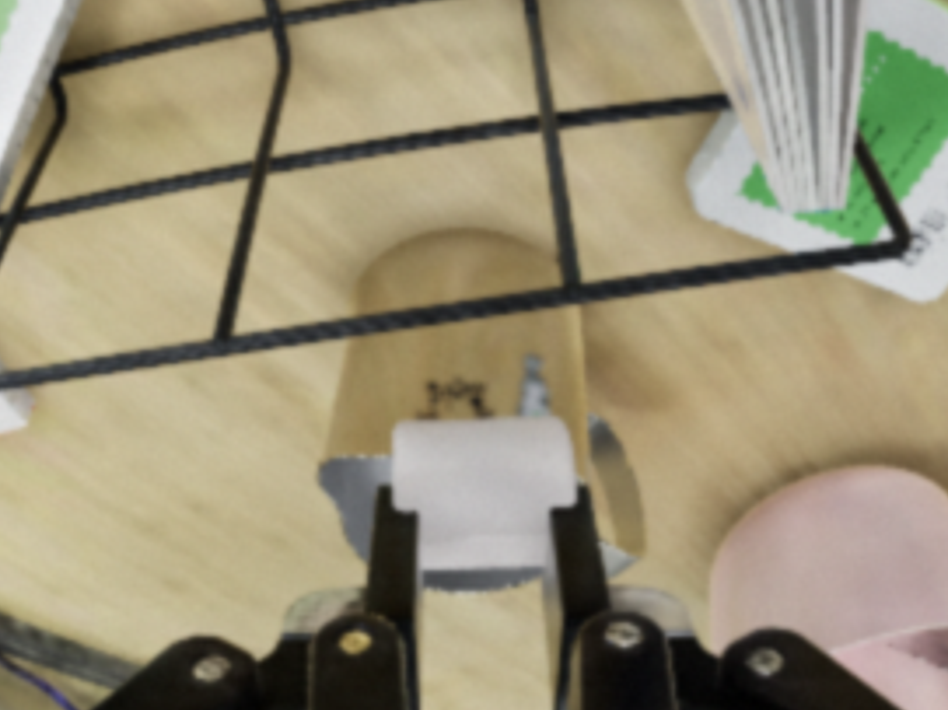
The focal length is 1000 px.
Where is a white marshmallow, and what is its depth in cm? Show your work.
Pixel: (505, 491)
Opposite edges: (392, 496), (576, 489)
Apparent size = sqrt((576 - 392)^2 + (496 - 489)^2) = 184 px
True size ≈ 3.0 cm
Depth = focal length * true size / apparent size = 1000 * 3.0 / 184 = 16.3 cm
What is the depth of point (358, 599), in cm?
14.2
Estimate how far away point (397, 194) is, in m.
0.294
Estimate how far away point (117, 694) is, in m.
0.115
